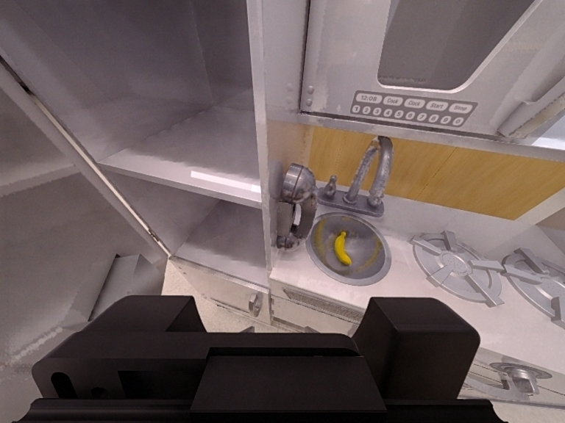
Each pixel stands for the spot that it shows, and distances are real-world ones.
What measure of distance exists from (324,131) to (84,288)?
0.88 metres

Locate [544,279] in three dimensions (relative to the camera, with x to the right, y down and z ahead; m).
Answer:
(0.440, 0.114, 0.290)

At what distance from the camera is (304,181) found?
184 millimetres

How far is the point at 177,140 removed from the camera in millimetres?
270

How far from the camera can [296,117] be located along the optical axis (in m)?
0.20

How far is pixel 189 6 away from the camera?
28.7 centimetres

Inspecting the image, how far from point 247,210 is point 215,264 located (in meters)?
0.17

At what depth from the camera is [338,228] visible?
0.39 metres

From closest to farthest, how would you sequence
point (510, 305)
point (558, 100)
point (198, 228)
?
1. point (558, 100)
2. point (510, 305)
3. point (198, 228)

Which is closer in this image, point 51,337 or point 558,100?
point 558,100

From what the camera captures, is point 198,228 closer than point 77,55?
No

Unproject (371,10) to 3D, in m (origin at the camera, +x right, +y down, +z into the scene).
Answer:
(0.071, -0.159, 0.136)

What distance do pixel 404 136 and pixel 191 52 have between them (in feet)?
1.25

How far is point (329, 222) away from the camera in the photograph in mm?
384

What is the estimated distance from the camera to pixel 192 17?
297 mm

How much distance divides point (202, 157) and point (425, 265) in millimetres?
398

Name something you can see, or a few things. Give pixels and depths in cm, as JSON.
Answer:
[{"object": "tap spout", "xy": [387, 160], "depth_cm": 23.7}, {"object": "yellow banana", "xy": [340, 244], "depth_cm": 37.3}, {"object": "gray basin", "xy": [359, 273], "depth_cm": 33.6}, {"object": "knob", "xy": [523, 380], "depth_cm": 23.4}]

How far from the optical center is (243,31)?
0.29 metres
